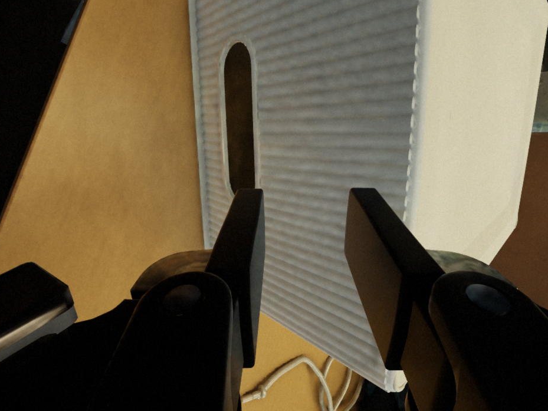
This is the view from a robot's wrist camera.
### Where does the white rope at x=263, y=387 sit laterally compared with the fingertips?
Left: 2.8cm

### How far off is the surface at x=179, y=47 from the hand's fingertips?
17.8cm

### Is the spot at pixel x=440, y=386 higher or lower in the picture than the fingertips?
Lower

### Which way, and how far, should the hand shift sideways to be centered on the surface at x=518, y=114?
Right: 25.6cm

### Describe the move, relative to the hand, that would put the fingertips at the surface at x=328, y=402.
Right: 5.1cm, then down: 35.9cm, then forward: 16.5cm

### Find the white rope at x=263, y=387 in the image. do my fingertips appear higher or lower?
Higher

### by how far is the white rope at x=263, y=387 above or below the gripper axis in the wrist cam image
Down: 26.6cm

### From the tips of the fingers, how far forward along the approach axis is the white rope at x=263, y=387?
12.4cm

